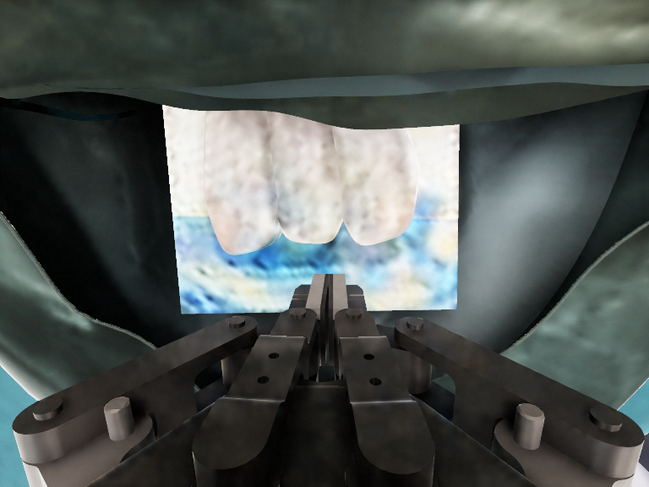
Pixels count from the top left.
Q: Looking at the image, how far left or right of the fingertips is the surface at <620, 122>?
A: Looks like 13.0cm to the right.
Q: Find how much the surface at <620, 122> is above or below the end effector axis, per the wrist camera.
A: 7.3cm up in the tool frame.
Q: How far left/right must the TCP travel to sit in line with the surface at <424, 312>?
A: Approximately 4.7cm to the right.
Q: Is the gripper more to the left than the surface at <582, 205> is?
A: yes
Q: What vertical correction in the tool frame aligns the tool tip with the surface at <424, 312>?
A: Looks like 1.8cm down.
Q: How far must I push the gripper forward so the fingertips line up with the surface at <620, 122>?
A: I'd say 3.6cm.
Q: Could you estimate how far the surface at <582, 205> is from the camera?
A: Somewhere near 17.1cm.
